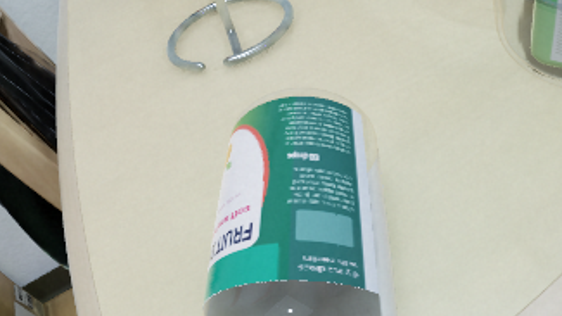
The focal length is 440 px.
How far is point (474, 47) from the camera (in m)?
0.338
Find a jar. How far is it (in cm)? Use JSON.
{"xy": [274, 277], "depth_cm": 14.2}
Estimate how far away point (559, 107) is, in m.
0.275
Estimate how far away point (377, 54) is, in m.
0.355
